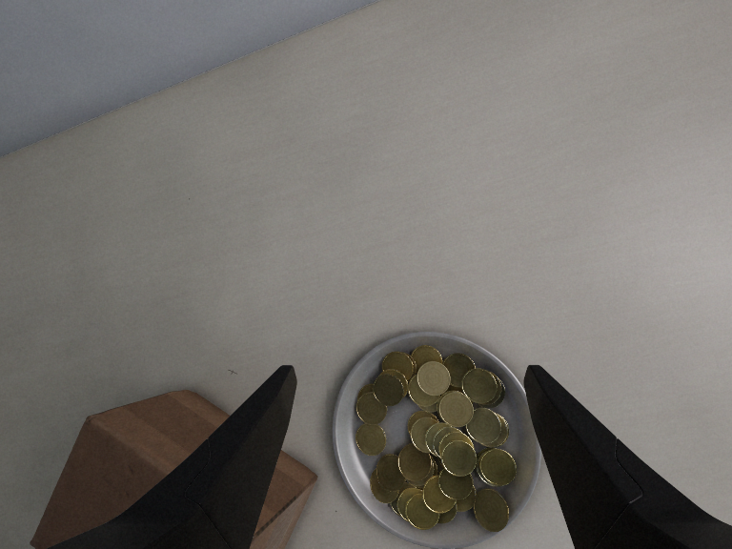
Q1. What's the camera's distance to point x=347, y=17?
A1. ~15.5 inches

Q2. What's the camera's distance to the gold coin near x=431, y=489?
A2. ~12.5 inches

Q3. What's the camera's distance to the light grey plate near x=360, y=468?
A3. ~13.8 inches

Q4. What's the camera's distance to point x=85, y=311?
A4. ~19.4 inches

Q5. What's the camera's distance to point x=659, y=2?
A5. ~11.2 inches

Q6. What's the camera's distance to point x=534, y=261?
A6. ~12.2 inches

